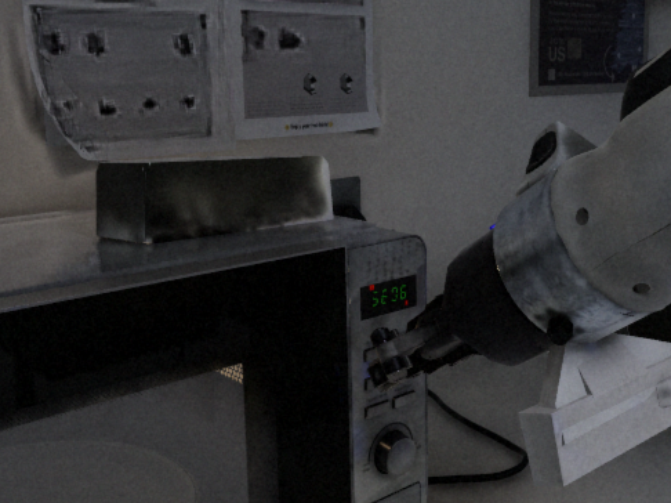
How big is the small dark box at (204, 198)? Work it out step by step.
Actual size ≈ 17.8 cm
Edge pixels: (95, 203), (331, 193)
Apparent size = √((331 − 95)² + (203 − 193)²) = 236 px
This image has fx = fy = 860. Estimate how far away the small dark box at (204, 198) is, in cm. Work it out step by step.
Distance from the camera = focal length × actual size / apparent size = 860 × 17.8 / 236 = 64.9 cm
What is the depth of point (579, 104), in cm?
130.7
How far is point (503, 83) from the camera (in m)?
1.176
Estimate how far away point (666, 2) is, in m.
1.451
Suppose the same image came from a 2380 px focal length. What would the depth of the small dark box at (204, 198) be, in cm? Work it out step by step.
Distance from the camera = focal length × actual size / apparent size = 2380 × 17.8 / 236 = 179.5 cm
